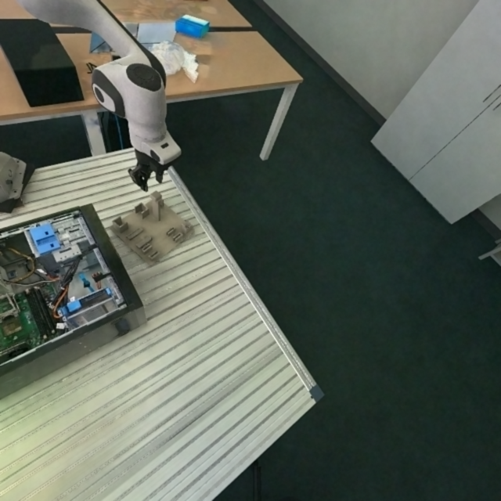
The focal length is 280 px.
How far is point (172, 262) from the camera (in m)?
0.98
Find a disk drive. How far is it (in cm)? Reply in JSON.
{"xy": [67, 313], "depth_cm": 68.4}
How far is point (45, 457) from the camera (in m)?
0.66
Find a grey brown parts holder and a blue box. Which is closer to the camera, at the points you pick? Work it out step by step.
Grey brown parts holder: at (147, 239), depth: about 97.9 cm
Blue box: at (186, 20), depth: about 177.7 cm
Comparison: 97.9 < 177.7
Answer: grey brown parts holder
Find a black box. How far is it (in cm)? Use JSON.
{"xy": [34, 76], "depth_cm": 111.8}
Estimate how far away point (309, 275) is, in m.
2.06
